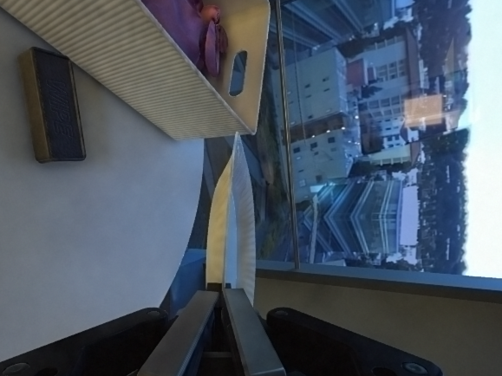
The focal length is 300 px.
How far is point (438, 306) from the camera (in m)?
1.42
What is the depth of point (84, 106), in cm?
41.5
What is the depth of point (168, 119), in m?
0.51
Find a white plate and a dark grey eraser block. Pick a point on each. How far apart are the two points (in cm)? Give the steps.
White plate: pixel (227, 267), depth ≈ 26.5 cm
Dark grey eraser block: pixel (61, 107), depth ≈ 35.6 cm
Offset in the image plane ≈ 26.2 cm
Depth offset = 35.6 - 26.5 = 9.1 cm
Total distance = sqrt(offset in the image plane^2 + depth offset^2) = sqrt(26.2^2 + 9.1^2) = 27.7 cm
